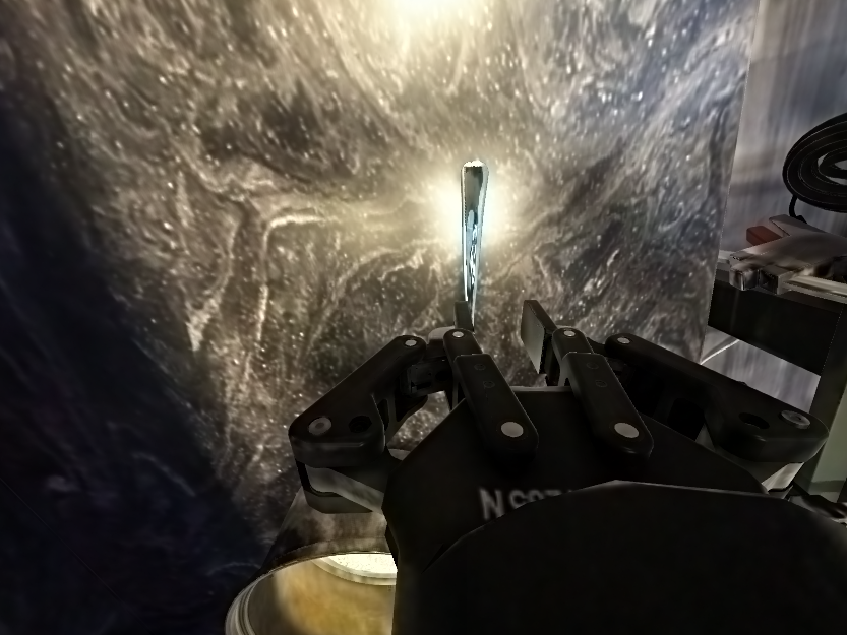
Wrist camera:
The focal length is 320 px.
- How far should you strafe to line up with the spot at (x=657, y=264)?
- Right 11.8 cm
- Tell me how the hand must move, in its own frame, to be at the silver fork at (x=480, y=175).
- Left 0.4 cm; up 6.6 cm; forward 5.3 cm
- remaining end effector advance to the spot at (x=175, y=326)?
- 4.7 cm
- The gripper needs to line up with the spot at (x=175, y=326); what side-to-side move does that take?
- Left 21.0 cm
- On the wrist camera, does the arm need to shift up or down to be pointed dead at the spot at (x=657, y=264)?
- Up
